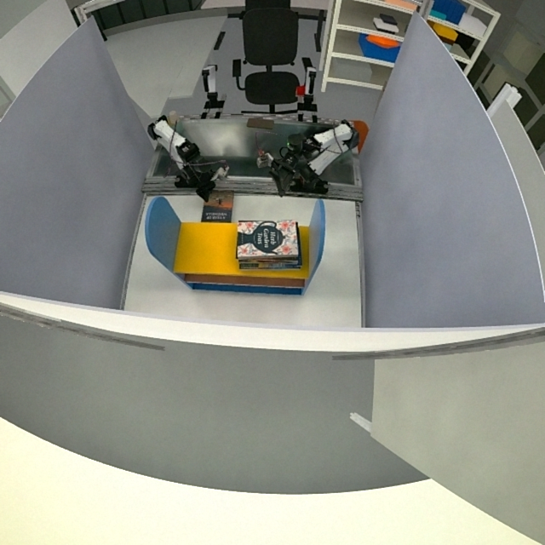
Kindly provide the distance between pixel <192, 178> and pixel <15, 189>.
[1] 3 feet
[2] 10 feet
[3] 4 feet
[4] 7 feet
[1] 3 feet
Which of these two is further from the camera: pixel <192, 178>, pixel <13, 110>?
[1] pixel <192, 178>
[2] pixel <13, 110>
[1] pixel <192, 178>
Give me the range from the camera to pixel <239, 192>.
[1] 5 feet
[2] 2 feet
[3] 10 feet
[1] 5 feet
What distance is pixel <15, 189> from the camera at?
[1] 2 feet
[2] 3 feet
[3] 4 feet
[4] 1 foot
[1] 2 feet
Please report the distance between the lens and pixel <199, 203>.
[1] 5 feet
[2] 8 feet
[1] 5 feet
